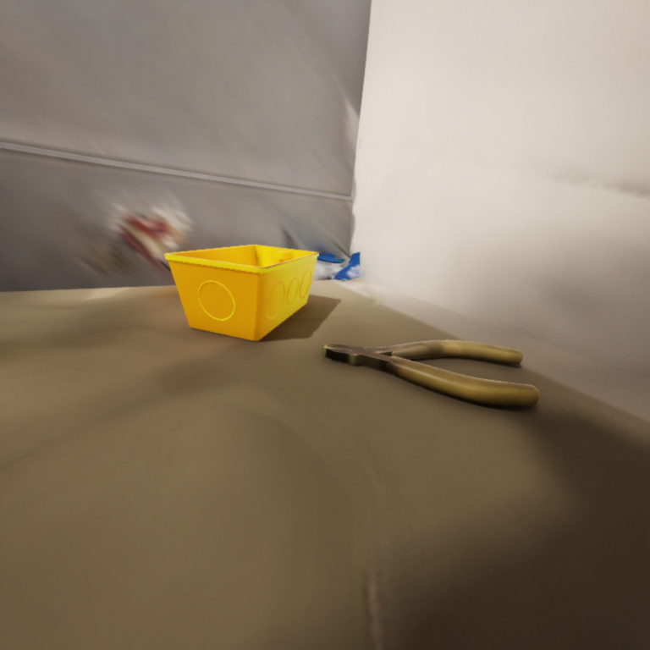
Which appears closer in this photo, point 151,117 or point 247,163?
point 151,117

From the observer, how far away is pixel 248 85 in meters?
0.288

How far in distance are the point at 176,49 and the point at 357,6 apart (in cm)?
23.2

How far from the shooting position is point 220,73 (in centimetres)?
27.3

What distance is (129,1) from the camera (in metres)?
0.225

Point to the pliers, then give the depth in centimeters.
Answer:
(421, 374), 12.7 centimeters

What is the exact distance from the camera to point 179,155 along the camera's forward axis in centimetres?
27.9

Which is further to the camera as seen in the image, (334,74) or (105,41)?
(334,74)

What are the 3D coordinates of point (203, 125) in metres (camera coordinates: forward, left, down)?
(0.281, 0.132, -0.217)

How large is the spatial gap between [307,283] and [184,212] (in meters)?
0.183

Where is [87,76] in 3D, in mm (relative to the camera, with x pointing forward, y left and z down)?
(228, 210, -220)

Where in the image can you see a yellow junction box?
(274, 293)

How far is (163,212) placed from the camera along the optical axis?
0.926 ft

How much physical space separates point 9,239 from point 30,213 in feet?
0.094

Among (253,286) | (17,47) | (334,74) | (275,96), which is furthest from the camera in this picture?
(334,74)

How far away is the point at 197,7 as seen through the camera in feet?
0.810

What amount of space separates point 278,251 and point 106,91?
21.9 cm

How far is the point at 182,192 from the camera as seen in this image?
0.940ft

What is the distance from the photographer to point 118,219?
264mm
